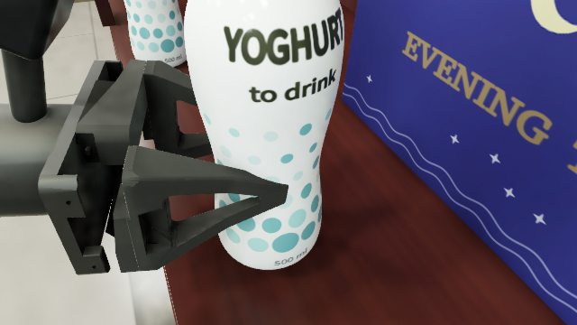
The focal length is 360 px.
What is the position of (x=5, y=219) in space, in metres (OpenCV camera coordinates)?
(-1.105, 0.224, 1.422)

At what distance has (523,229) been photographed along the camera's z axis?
251 mm

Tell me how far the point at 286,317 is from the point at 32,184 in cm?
16.4

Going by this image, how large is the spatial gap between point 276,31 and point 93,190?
121mm

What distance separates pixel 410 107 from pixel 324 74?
19.8cm

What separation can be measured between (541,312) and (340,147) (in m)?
0.205

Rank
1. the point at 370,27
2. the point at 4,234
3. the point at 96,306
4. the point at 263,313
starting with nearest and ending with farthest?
the point at 263,313 → the point at 370,27 → the point at 96,306 → the point at 4,234

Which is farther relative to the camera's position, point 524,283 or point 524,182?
point 524,283

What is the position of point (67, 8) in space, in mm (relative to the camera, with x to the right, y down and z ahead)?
(-88, -61, 145)

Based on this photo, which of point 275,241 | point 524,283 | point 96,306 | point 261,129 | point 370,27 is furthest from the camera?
point 96,306

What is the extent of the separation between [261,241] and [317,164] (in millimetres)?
55

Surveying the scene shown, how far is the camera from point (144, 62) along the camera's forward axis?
8.05 inches

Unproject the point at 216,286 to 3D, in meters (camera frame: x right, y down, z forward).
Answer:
(-0.050, 0.086, 0.252)

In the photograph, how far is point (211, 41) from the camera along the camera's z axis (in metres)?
0.134

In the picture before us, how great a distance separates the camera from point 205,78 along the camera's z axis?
146 mm

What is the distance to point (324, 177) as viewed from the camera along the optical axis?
1.094ft

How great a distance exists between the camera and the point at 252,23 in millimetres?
127

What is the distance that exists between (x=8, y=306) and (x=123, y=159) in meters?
1.389

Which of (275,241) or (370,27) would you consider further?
(370,27)

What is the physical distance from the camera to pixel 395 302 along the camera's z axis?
249 mm

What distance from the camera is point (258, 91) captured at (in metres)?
0.140

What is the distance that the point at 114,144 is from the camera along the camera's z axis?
0.161 metres

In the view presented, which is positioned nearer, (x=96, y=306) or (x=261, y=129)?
(x=261, y=129)
